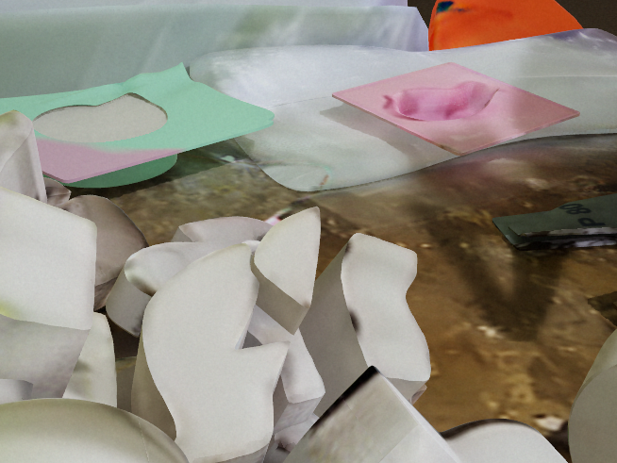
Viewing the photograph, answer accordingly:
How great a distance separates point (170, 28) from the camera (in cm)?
59.0

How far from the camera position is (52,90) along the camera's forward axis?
0.60m

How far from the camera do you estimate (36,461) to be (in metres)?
0.16

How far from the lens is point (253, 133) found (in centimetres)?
50.8

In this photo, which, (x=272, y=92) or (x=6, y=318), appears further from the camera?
(x=272, y=92)

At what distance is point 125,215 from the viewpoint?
0.35 m

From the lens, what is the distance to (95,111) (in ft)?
1.56

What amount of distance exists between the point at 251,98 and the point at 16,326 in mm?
377

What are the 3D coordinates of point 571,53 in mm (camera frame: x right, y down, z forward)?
(149, -101, 607)

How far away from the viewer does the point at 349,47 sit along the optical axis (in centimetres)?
59.2

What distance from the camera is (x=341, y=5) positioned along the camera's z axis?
66.7cm

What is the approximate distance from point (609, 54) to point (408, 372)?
41.3cm

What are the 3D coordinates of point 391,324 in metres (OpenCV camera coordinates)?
(0.021, 0.023, 0.269)

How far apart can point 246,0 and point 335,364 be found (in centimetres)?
45.9

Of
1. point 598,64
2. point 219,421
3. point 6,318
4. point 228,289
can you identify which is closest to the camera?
point 6,318

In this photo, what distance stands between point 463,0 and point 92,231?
89.0 cm

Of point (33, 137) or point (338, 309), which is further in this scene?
point (33, 137)
